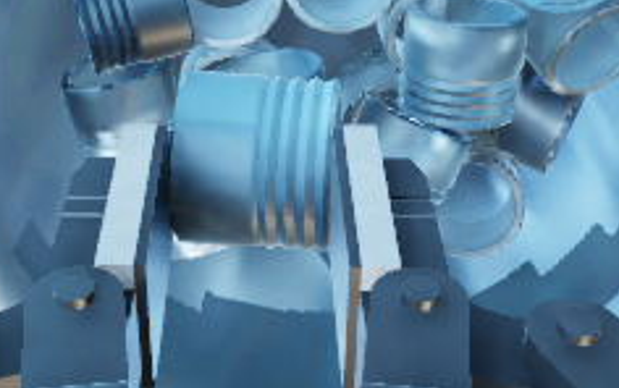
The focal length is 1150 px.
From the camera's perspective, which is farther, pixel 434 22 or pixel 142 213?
pixel 434 22

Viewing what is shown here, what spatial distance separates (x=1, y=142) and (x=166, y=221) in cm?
11.6

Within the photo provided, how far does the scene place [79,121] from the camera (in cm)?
28.3

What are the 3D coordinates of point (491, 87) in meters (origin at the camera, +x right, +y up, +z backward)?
(0.041, 0.024, -0.264)

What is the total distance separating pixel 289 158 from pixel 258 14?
0.120m

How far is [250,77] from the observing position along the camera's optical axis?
7.27 inches

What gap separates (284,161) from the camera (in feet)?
0.575

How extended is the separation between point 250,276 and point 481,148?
0.076 m

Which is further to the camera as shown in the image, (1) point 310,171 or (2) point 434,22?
(2) point 434,22

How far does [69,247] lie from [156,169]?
18mm

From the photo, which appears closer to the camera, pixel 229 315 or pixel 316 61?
pixel 316 61

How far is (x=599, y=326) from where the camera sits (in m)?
0.136

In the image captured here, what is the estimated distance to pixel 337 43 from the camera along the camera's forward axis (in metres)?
0.313

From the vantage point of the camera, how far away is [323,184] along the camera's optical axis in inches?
6.90

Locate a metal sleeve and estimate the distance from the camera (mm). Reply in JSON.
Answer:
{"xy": [239, 129], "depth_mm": 176}

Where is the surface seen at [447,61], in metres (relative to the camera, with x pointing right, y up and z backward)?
(0.031, 0.030, -0.260)

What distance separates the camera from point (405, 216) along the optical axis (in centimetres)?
16.4

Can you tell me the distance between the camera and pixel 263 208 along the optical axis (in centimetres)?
17.8
